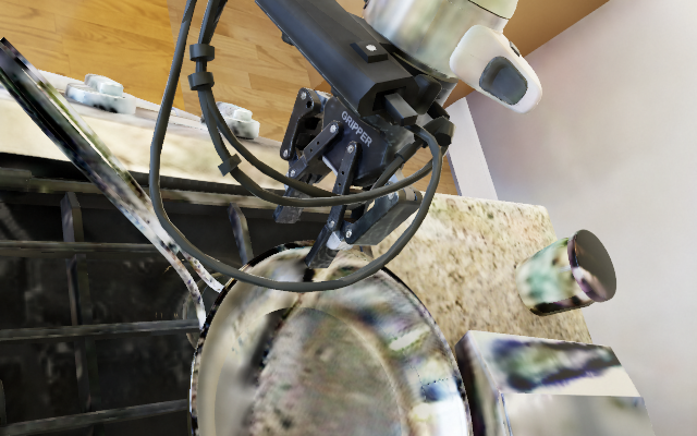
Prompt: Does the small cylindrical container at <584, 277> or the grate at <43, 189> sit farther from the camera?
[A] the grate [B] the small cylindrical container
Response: B

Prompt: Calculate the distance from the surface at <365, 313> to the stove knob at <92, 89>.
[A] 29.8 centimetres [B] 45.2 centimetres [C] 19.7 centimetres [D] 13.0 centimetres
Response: A

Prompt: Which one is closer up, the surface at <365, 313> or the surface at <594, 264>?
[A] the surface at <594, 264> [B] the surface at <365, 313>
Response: B

